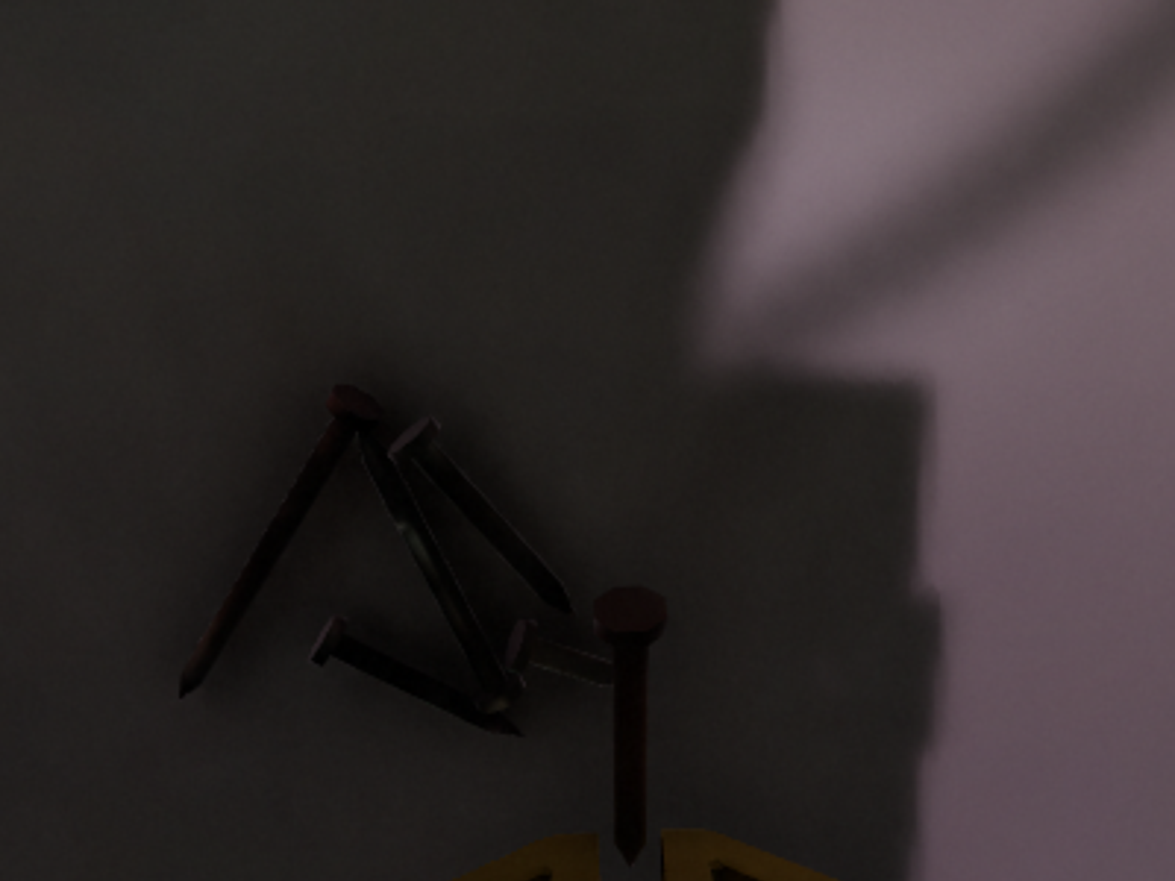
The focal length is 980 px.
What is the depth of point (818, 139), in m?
0.092
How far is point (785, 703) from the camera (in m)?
0.113
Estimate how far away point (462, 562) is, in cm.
10.8
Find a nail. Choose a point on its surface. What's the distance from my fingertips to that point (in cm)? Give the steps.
Where the fingertips would meet: pixel (631, 865), depth ≈ 9.0 cm
Nail: pixel (509, 544), depth ≈ 10.3 cm
Ahead = object depth - fingertip depth = 10.3 - 9.0 = 1.3 cm
Right of the fingertips ≈ -1.2 cm
Down from the fingertips ≈ -2.8 cm
Total distance = √(ahead² + right² + down²) = √(1.3² + (-1.2)² + (-2.8)²) = 3.3 cm
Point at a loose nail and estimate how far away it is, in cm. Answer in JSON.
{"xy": [618, 609], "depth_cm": 7.5}
